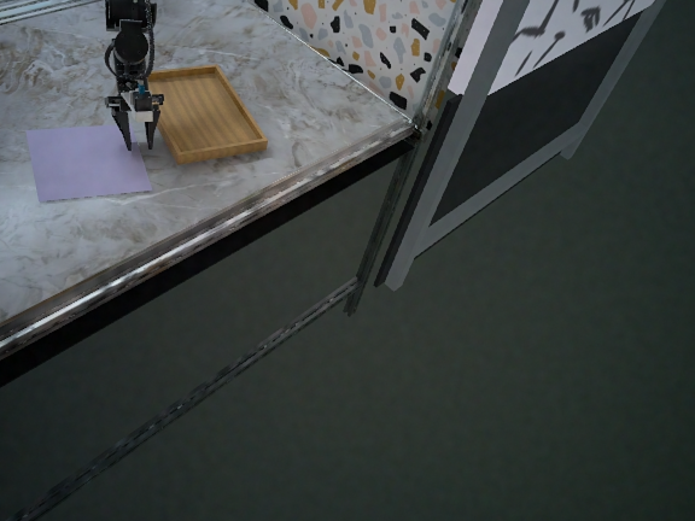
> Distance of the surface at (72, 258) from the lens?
roughly 3.8 feet
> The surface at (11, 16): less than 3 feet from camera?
no
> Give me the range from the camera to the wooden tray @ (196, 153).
roughly 4.4 feet
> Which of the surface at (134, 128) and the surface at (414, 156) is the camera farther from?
the surface at (414, 156)
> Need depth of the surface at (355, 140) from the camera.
roughly 5.0 feet
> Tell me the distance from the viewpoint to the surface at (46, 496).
roughly 4.8 feet
